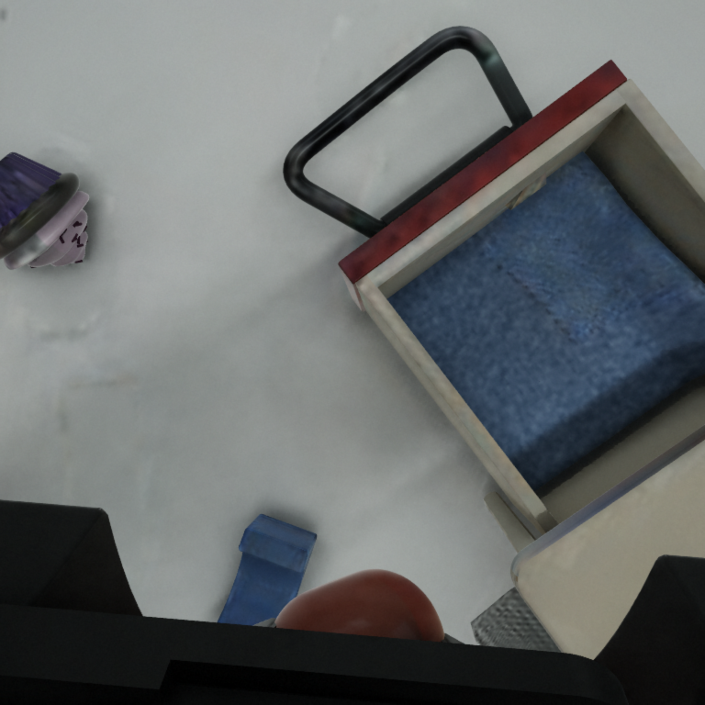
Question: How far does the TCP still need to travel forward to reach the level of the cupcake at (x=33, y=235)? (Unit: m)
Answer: 0.149

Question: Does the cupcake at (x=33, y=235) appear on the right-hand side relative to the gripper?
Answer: No.

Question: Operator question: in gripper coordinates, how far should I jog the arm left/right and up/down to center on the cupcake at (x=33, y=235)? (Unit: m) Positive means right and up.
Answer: (-0.147, 0.061)

